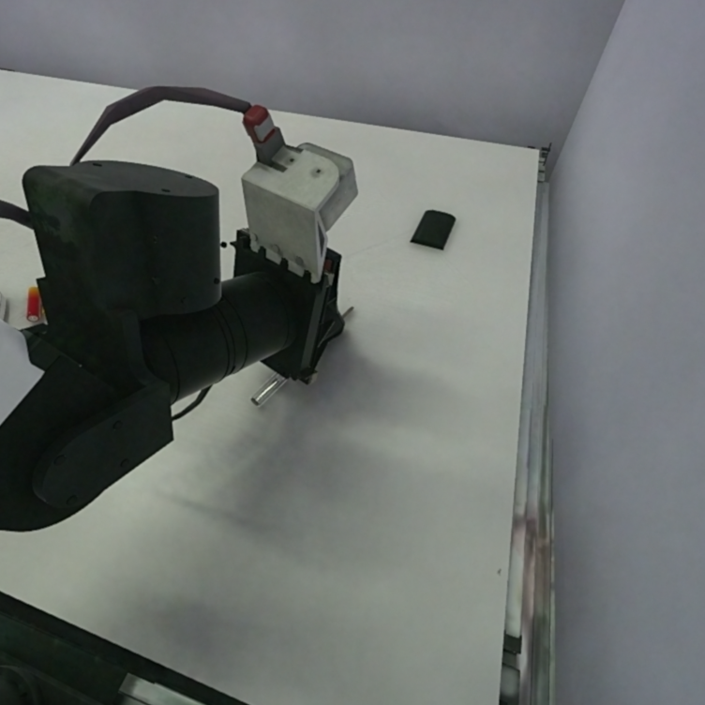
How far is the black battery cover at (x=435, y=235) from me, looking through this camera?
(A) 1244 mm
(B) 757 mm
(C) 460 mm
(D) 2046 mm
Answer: (C) 460 mm
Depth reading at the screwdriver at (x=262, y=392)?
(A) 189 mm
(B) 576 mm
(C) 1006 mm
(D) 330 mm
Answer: (D) 330 mm
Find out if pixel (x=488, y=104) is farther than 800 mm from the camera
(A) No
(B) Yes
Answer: (A) No
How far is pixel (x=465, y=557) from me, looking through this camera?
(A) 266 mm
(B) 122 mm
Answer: (A) 266 mm
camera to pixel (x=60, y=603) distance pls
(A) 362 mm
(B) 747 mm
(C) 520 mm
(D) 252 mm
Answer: (D) 252 mm
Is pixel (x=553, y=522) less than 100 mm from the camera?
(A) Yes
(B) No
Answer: (B) No
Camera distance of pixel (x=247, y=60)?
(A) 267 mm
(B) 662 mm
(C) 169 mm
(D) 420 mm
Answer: (B) 662 mm
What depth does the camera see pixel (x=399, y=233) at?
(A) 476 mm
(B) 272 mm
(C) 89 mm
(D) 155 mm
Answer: (A) 476 mm
